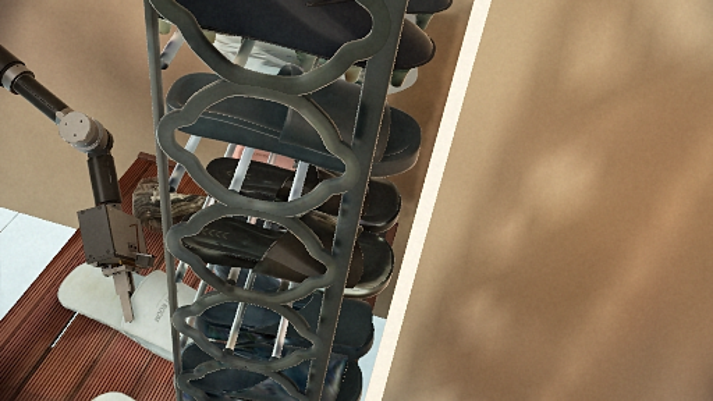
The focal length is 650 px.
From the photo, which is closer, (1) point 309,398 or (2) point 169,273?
(2) point 169,273

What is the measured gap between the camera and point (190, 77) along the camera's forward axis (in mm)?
712

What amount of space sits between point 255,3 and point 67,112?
2.103 feet

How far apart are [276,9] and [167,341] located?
664 millimetres

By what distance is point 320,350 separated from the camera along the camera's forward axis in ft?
2.54

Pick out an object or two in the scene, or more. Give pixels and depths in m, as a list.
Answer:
- metal shoe rack [357, 158]: 0.565 m

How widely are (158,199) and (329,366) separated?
51.2 centimetres

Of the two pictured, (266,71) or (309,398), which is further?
(309,398)

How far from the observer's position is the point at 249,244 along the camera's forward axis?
753mm

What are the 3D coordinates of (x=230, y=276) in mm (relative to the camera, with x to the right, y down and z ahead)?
(-144, 87, 738)

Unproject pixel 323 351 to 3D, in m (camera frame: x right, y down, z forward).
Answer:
(-0.039, 0.182, 0.777)

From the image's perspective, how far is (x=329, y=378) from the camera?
92.2cm

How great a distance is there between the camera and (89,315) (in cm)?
104.3

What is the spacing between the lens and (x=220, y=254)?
73.0 cm

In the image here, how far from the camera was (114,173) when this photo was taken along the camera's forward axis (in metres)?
1.06

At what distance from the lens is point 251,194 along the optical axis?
0.81m

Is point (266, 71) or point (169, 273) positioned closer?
point (169, 273)

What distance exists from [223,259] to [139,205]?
1.795ft
